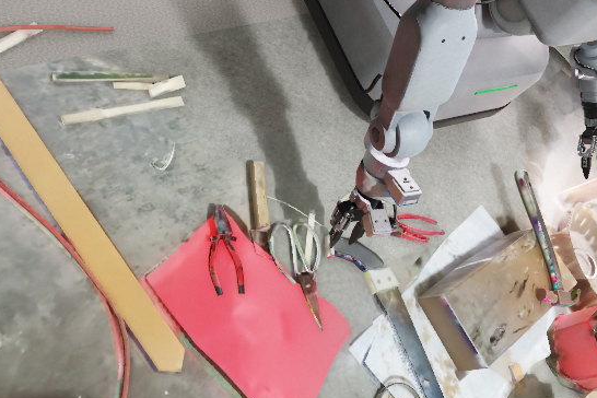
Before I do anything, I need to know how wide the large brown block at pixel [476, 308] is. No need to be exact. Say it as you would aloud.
Twenty-one centimetres
